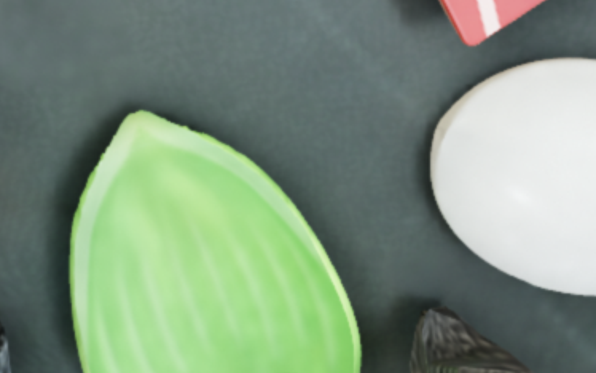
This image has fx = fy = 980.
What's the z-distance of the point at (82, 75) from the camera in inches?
~4.5 in
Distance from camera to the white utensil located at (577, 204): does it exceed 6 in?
No
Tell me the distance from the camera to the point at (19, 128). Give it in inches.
~4.6 in
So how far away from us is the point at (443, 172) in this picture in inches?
~4.7 in
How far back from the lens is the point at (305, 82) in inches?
~4.6 in
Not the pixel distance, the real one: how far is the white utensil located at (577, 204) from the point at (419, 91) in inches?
~0.9 in
